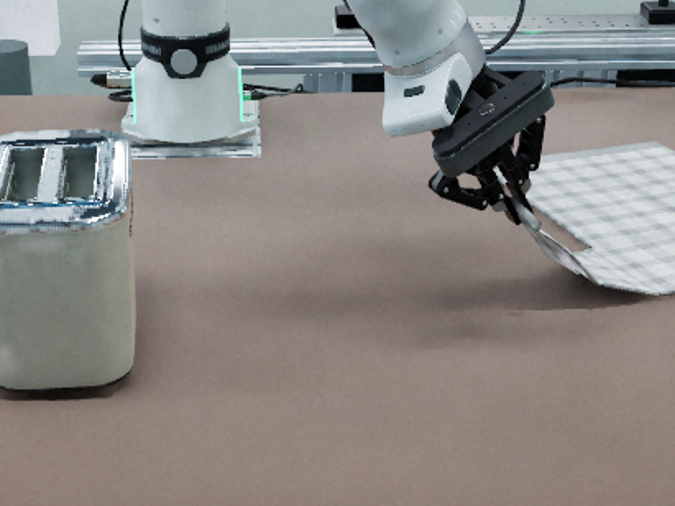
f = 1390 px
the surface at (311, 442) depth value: 1.21 m
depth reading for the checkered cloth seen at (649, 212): 1.68 m
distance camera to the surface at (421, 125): 1.25 m
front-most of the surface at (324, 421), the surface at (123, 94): The surface at (324, 421)
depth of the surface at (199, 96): 1.85 m
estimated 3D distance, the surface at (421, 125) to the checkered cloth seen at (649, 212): 0.53 m
